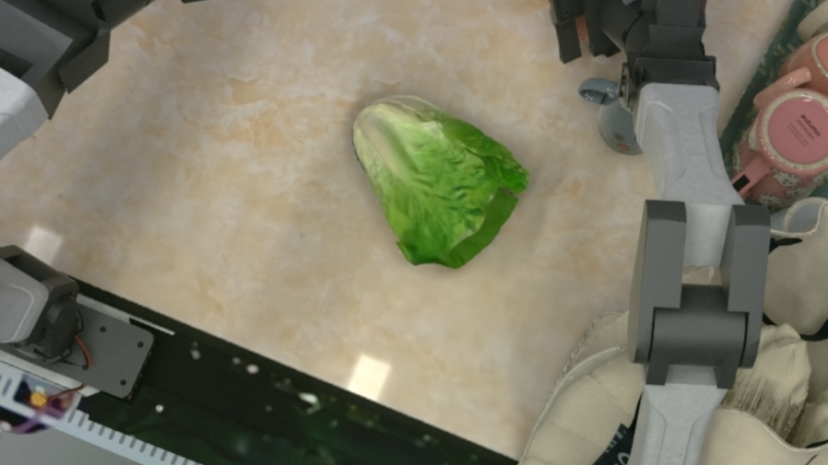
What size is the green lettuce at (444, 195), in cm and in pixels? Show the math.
Actual span ≈ 17.8 cm
Edge pixels: (351, 135), (499, 231)
Span in the image = √((499 - 351)² + (231 - 135)²) = 176 px
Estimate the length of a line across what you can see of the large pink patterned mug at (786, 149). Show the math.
Actual span ≈ 8.6 cm
Edge pixels: (752, 123), (824, 177)
Span in the image = √((824 - 752)² + (177 - 123)²) = 90 px
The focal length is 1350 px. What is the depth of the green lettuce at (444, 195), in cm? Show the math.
Distance from the camera = focal length × actual span / span in the image = 1350 × 17.8 / 176 = 136.5 cm
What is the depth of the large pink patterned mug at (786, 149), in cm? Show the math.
Distance from the camera = focal length × actual span / span in the image = 1350 × 8.6 / 90 = 129.0 cm
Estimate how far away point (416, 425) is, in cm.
134.2
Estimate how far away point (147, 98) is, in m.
1.39
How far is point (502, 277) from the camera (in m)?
1.36
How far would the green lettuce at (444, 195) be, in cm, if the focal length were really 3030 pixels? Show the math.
Distance from the camera = focal length × actual span / span in the image = 3030 × 17.8 / 176 = 306.4 cm
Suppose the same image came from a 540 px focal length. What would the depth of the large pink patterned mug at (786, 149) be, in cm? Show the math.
Distance from the camera = focal length × actual span / span in the image = 540 × 8.6 / 90 = 51.6 cm
